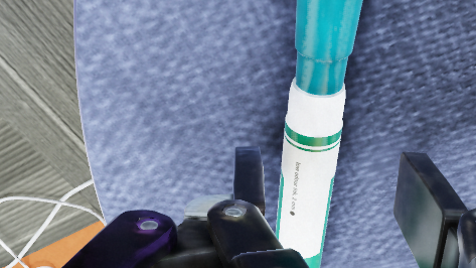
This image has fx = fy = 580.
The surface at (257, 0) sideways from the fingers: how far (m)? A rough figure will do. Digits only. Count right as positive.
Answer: -0.02
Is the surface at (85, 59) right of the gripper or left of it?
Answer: left
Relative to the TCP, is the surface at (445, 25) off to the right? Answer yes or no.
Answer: Yes.
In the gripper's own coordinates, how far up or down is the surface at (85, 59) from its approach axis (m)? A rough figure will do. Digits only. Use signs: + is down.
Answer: -0.03
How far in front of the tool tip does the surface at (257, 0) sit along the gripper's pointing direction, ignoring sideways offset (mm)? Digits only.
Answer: 7
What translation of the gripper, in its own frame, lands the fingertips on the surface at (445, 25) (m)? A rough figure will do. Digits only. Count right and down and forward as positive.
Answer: (0.03, -0.04, 0.01)
